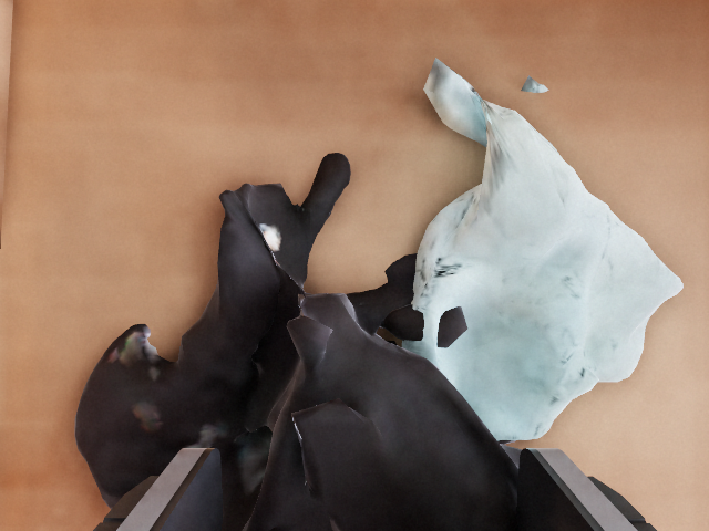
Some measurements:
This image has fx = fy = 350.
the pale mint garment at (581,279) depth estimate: 10.2 cm.
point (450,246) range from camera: 11.3 cm.
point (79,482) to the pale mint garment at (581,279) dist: 17.5 cm.
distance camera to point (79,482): 12.1 cm.
